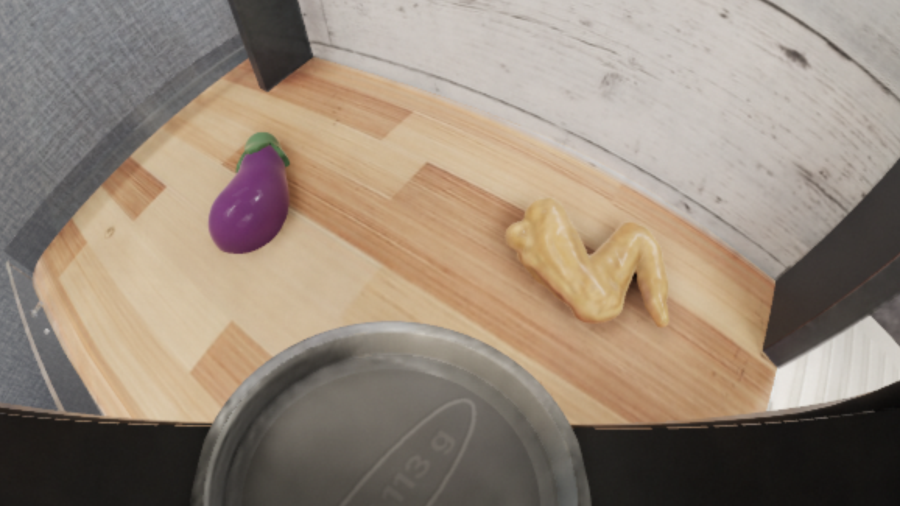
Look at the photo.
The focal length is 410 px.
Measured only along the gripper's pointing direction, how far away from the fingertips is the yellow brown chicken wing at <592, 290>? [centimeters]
That'd be 7.0 centimeters.
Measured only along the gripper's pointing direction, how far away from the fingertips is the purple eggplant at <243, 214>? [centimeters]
That'd be 11.4 centimeters.
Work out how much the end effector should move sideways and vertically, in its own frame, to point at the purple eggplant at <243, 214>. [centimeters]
Move the gripper 7.0 centimeters left and 2.3 centimeters up.
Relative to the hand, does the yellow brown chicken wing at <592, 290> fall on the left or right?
Easy: right.
